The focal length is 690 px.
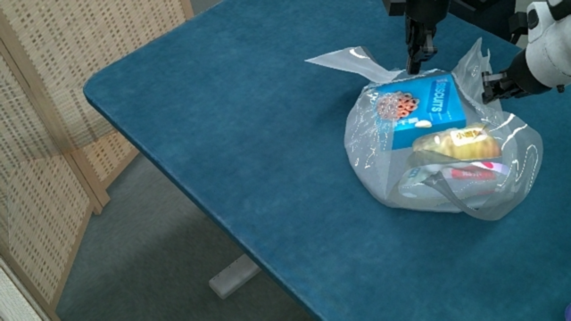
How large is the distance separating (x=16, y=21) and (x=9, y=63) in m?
0.11

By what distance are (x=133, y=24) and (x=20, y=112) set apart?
19.91 inches

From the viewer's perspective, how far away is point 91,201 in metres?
2.21

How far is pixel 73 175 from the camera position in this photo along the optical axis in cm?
210.0

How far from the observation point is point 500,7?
155.6cm

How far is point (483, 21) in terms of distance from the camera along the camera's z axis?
1.55 m

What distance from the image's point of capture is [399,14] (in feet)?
3.65

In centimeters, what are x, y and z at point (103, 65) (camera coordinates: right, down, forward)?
(-55.7, -29.0, 209.8)

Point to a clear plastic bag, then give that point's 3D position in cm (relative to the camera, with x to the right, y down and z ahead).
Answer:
[394, 168], at (19.3, 1.5, 121.6)

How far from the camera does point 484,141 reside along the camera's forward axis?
115.8 cm

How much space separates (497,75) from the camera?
3.563 ft

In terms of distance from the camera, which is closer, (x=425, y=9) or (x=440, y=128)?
(x=425, y=9)

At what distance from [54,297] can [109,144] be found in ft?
1.71

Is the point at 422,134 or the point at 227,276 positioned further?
the point at 227,276

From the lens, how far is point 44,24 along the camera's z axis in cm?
185.3

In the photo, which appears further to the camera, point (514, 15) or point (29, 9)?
point (29, 9)

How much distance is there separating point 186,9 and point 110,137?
52.5 centimetres

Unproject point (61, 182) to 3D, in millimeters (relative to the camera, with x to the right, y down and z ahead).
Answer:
(-661, 64, 2024)
